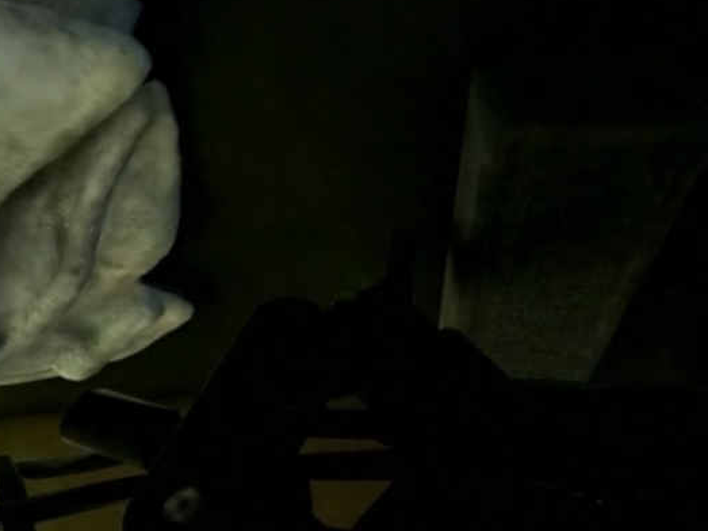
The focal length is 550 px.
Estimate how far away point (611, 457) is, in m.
0.083
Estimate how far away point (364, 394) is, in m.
0.125
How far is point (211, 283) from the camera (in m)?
0.194
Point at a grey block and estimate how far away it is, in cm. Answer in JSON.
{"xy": [570, 190], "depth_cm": 12.8}
